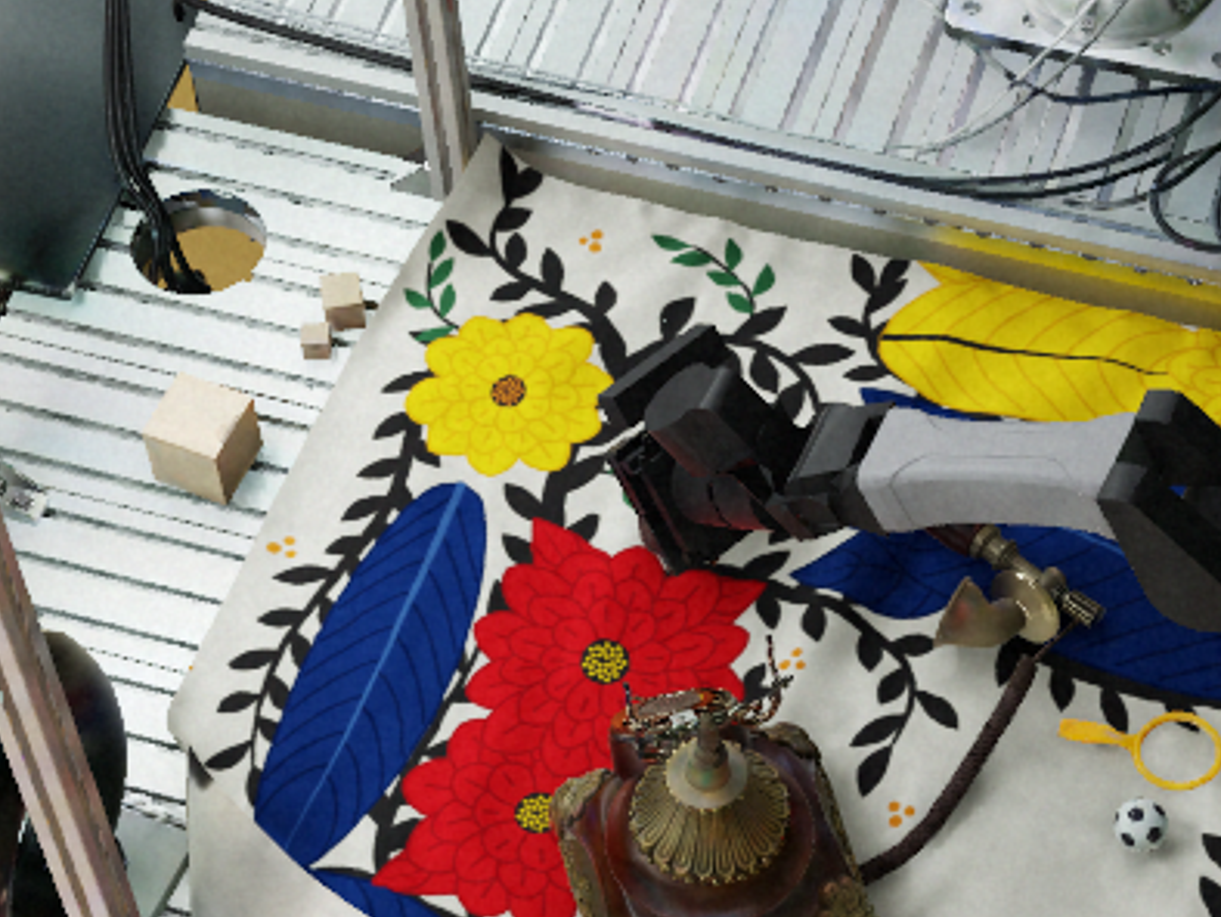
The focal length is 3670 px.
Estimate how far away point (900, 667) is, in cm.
252.0
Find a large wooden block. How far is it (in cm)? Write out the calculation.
Pixel: (181, 447)
Edge pixels: (184, 489), (221, 387)
Size in the image = √((221 − 184)² + (489 − 387)²) = 109 px
Physical size ≈ 7.8 cm
Depth = focal length × physical size ÷ size in the image = 3670 × 7.8 ÷ 109 = 262.6 cm
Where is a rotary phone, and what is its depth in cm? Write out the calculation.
Pixel: (664, 850)
Edge pixels: (570, 880), (833, 795)
Size in the image = √((833 − 570)² + (880 − 795)²) = 276 px
Physical size ≈ 18.2 cm
Depth = focal length × physical size ÷ size in the image = 3670 × 18.2 ÷ 276 = 242.0 cm
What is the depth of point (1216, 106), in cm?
266.9
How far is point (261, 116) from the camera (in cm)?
279.8
